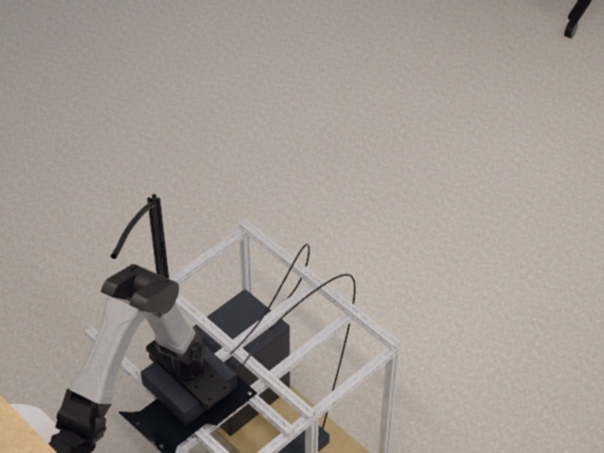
In the real scene, the spot at x=240, y=359 and the spot at x=288, y=433 are separated by 0.22m, point to point.
The distance between the lens and the spot at x=253, y=397 is 2.77m.
The segment joining the spot at x=253, y=397 and the spot at x=189, y=312 has a length of 0.26m.
The camera sees the spot at x=144, y=433 at a depth of 2.70m.
The distance from the spot at x=144, y=433 to the spot at x=397, y=352 is 0.58m.
The range from the camera to the spot at x=240, y=359 is 2.85m.
The spot at x=257, y=330 appears at a camera distance of 2.90m.
